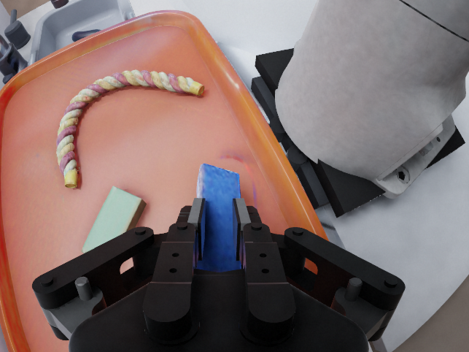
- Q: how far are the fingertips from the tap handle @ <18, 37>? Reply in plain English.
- Right now, the tap handle @ <18, 37> is 443 mm from the gripper tips.
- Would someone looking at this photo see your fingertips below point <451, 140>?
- Yes.
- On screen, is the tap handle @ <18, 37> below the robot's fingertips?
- No.
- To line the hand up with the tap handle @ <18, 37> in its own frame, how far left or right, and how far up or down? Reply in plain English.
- The sideways and vertical offset from the gripper's axis to the tap handle @ <18, 37> is 335 mm left and 204 mm up.
